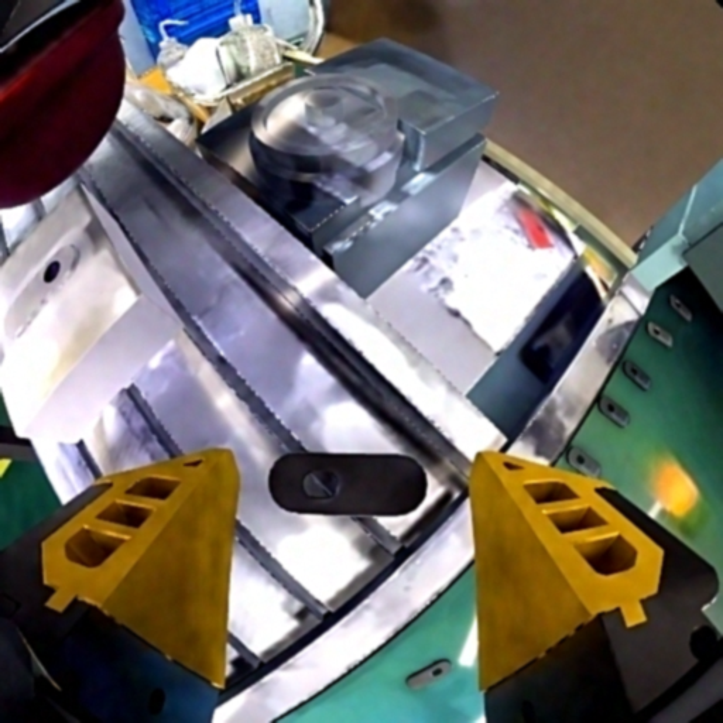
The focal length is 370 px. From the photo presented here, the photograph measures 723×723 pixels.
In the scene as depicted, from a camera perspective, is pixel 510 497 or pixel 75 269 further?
pixel 75 269

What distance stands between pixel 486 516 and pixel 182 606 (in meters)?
0.071

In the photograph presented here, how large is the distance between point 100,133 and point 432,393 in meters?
0.124

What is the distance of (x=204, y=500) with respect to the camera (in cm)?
7.1

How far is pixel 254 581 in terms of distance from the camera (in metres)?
0.103

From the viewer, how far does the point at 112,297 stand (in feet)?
0.311

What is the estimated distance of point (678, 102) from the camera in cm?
12.2

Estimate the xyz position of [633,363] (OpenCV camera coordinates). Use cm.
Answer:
(31.4, 0.2, 34.1)

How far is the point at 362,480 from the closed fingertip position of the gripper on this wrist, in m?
0.015

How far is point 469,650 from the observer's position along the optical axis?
271mm

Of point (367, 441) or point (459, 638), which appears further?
point (459, 638)

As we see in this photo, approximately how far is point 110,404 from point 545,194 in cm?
31.2

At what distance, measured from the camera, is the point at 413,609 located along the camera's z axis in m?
0.287

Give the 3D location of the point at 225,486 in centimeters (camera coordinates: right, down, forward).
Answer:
(-3.5, 3.2, 8.6)

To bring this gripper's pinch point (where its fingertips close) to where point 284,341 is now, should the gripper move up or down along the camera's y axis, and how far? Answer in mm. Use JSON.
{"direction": "up", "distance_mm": 34}

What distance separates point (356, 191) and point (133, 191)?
0.110 metres

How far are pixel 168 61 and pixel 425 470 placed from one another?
0.685 metres

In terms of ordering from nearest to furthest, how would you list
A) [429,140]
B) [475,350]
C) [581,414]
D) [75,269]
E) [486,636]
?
[486,636]
[75,269]
[429,140]
[475,350]
[581,414]

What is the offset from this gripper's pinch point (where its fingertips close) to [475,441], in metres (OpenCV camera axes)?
(0.040, -0.001, 0.020)

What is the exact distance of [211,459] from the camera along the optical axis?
0.082 meters

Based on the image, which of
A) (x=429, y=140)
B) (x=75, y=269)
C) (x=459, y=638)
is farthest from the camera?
(x=459, y=638)

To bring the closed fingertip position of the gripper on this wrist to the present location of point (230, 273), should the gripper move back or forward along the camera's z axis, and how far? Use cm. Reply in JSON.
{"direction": "forward", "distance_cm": 3.5}

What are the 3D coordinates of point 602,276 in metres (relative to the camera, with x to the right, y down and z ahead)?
(0.331, -0.117, 0.417)

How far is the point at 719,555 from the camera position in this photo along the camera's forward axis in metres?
0.279

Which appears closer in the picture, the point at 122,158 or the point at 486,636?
the point at 486,636

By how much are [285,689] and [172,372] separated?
0.359 metres

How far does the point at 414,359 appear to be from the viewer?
12.2cm
